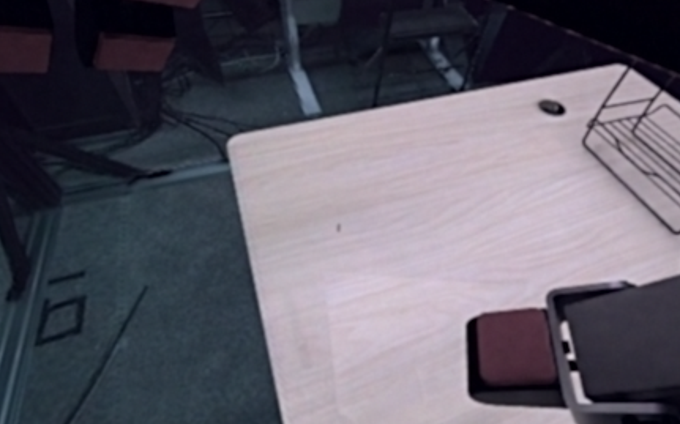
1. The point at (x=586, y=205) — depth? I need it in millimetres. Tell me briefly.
It's about 485 millimetres away.
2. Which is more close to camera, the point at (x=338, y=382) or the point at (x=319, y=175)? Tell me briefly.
The point at (x=338, y=382) is nearer.
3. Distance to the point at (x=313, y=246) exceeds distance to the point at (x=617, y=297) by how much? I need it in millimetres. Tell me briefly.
Approximately 357 millimetres.
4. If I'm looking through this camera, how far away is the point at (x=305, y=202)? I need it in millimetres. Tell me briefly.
Roughly 498 millimetres from the viewpoint.
